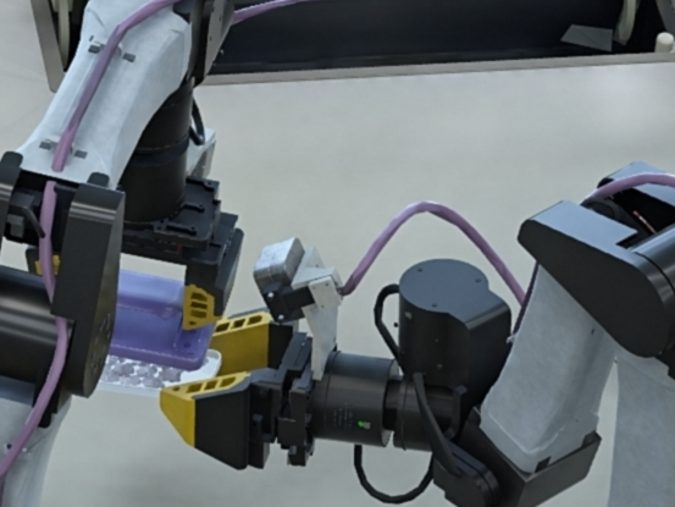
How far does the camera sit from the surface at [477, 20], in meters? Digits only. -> 3.76
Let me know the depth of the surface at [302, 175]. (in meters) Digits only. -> 3.49
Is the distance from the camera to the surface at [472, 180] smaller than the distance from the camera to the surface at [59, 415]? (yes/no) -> no
